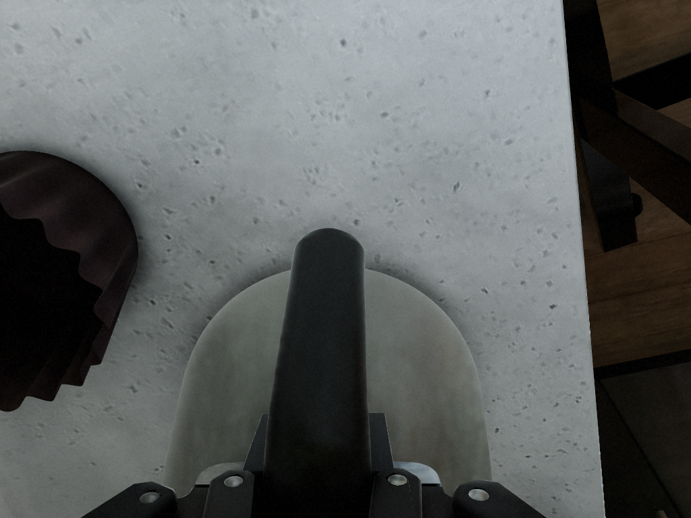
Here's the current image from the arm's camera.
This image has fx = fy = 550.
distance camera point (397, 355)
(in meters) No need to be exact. 0.22
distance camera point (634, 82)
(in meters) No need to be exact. 1.02
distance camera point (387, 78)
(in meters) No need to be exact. 0.24
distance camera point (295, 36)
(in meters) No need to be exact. 0.23
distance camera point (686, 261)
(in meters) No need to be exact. 1.33
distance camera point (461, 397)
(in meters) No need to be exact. 0.23
